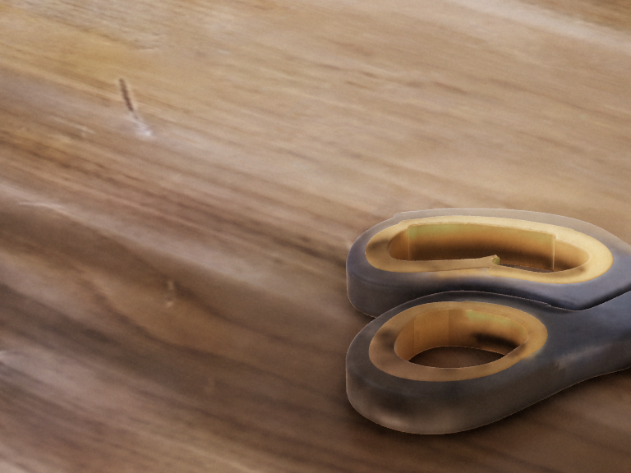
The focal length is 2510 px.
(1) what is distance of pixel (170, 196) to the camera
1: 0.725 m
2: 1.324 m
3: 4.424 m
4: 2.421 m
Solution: 1
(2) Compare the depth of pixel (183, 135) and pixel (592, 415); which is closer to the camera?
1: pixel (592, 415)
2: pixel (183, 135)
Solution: 1
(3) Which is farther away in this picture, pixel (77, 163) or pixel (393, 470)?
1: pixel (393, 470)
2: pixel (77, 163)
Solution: 2
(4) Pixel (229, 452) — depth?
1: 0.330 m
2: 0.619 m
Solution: 2
